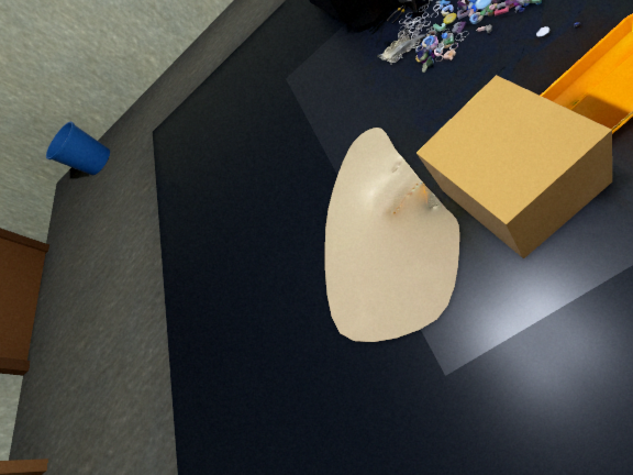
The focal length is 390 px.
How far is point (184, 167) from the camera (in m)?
2.076
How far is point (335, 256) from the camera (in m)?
1.264
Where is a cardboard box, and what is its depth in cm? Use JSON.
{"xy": [532, 164], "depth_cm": 81.5}
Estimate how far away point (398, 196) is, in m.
1.218
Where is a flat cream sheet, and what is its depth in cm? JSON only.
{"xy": [398, 227], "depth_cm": 117.4}
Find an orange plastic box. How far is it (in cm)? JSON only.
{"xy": [612, 79], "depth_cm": 100.5}
